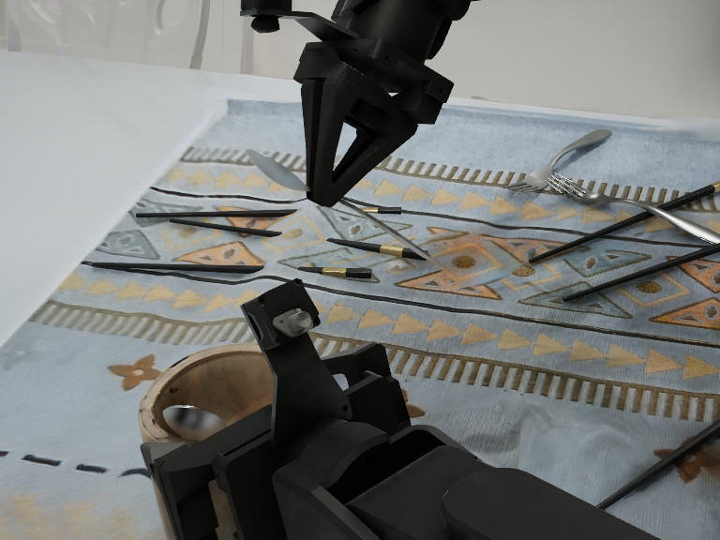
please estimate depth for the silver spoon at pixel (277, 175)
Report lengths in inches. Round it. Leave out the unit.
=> 29
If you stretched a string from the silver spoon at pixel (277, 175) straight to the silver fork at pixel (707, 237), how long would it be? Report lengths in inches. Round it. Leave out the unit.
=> 16
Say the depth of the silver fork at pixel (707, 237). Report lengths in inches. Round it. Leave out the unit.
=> 38
